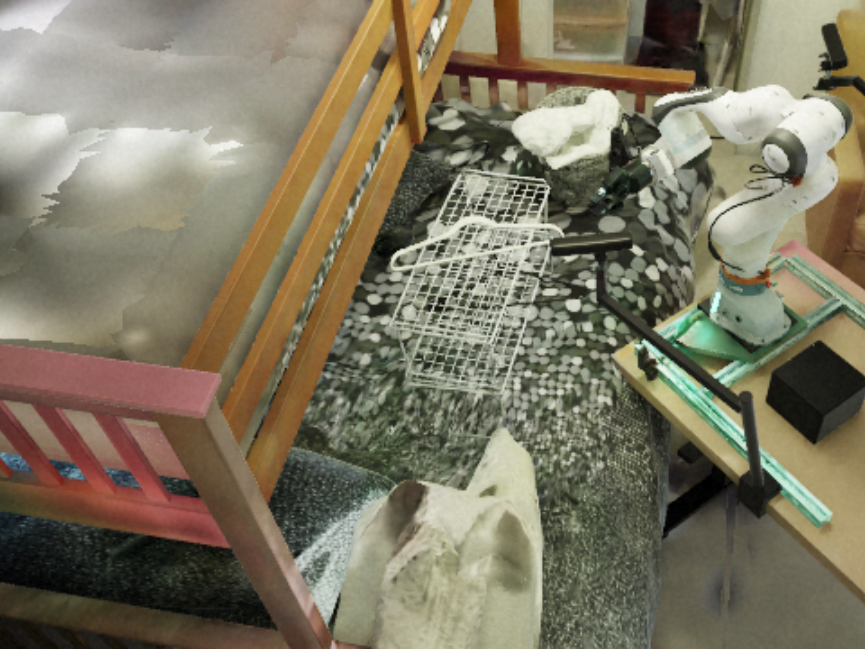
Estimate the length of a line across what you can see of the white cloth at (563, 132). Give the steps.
Physical span ~ 28.1 cm
Edges: (524, 146), (617, 115)
Span in the image = sqrt((617 - 524)**2 + (146 - 115)**2) = 98 px
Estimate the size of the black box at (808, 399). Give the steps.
Physical span ~ 21.1 cm
Edges: (788, 423), (844, 358)
Span in the image = sqrt((844 - 788)**2 + (423 - 358)**2) = 86 px
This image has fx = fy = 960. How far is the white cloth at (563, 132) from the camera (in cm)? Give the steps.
Distance = focal length * physical span / span in the image = 960 * 28.1 / 98 = 275.3 cm
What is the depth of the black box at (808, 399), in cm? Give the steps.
Distance = focal length * physical span / span in the image = 960 * 21.1 / 86 = 235.5 cm
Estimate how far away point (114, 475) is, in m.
2.183
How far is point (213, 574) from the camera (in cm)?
204.6
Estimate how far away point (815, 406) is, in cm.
227.6
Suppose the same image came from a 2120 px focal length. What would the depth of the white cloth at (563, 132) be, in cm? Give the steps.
Distance = focal length * physical span / span in the image = 2120 * 28.1 / 98 = 607.9 cm
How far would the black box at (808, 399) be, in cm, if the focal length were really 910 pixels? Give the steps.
Distance = focal length * physical span / span in the image = 910 * 21.1 / 86 = 223.3 cm
